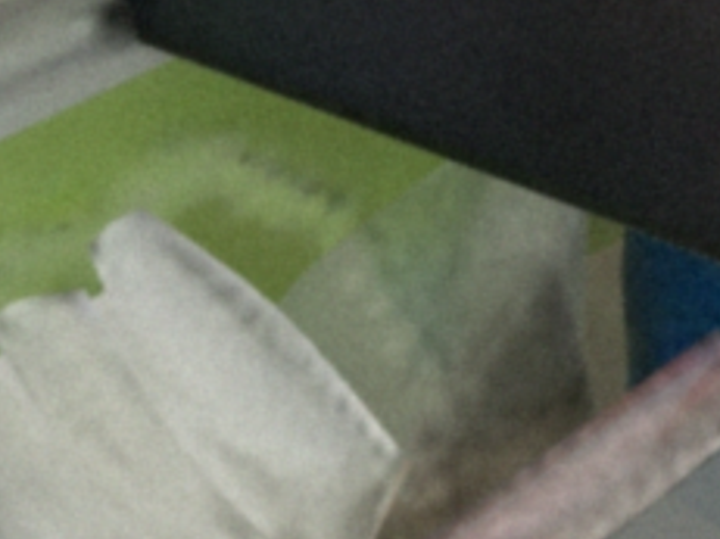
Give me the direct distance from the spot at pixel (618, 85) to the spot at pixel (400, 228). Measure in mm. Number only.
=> 166
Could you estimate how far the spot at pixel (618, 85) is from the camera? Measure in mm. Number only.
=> 996
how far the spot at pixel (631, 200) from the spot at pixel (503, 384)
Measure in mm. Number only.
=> 117
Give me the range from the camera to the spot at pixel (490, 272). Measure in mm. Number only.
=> 1136
